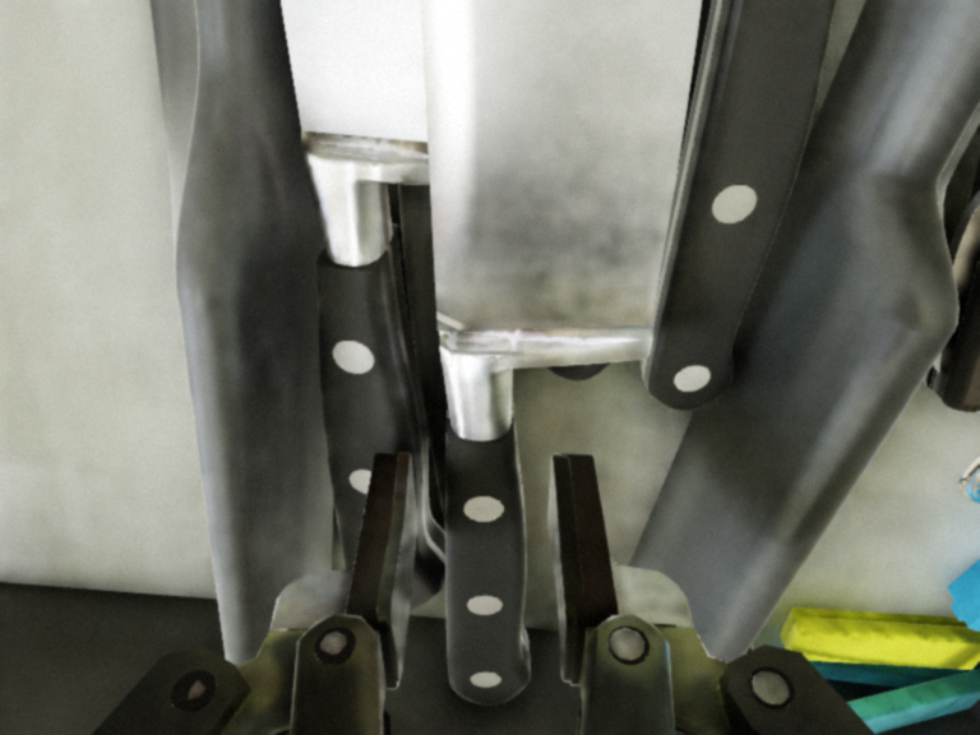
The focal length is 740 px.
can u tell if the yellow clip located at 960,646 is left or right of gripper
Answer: right
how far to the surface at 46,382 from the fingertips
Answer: 9.8 cm
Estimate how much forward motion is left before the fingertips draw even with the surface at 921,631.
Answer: 1.3 cm
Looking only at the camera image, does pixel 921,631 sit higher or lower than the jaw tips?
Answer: lower
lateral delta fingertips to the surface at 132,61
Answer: left by 5.6 cm
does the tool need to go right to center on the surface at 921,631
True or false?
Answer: true
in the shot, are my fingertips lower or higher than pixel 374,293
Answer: lower
